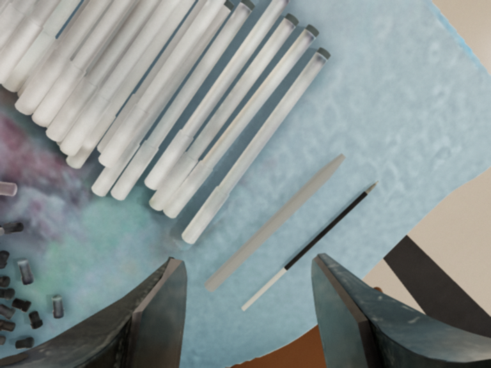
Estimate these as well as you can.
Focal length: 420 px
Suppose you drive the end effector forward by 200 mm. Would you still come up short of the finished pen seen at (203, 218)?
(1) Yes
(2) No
(2)
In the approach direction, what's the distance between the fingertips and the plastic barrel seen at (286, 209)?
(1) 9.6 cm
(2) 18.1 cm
(1)
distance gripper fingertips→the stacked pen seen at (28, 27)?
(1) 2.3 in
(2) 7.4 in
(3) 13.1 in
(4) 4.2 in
(2)
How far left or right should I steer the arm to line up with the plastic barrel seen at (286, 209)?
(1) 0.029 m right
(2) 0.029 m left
(1)
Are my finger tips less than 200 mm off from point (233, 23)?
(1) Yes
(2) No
(1)
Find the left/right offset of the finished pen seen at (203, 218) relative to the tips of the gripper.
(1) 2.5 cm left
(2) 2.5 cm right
(1)
